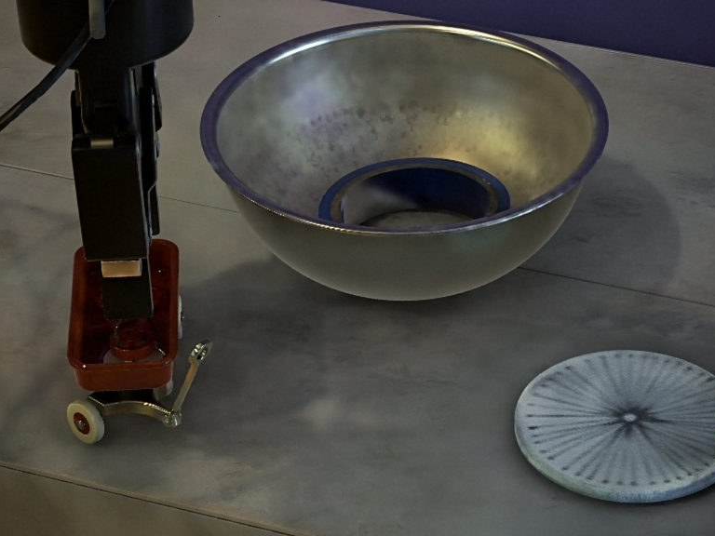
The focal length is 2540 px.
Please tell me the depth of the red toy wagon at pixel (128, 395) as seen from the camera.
~45.2 inches
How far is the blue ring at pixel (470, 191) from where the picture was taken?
~50.4 inches
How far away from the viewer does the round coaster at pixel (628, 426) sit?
~45.0 inches
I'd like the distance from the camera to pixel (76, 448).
~45.3 inches
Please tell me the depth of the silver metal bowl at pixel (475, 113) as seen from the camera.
~51.8 inches
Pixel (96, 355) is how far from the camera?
~45.9 inches
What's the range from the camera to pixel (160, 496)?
~44.2 inches
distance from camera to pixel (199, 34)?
~57.5 inches
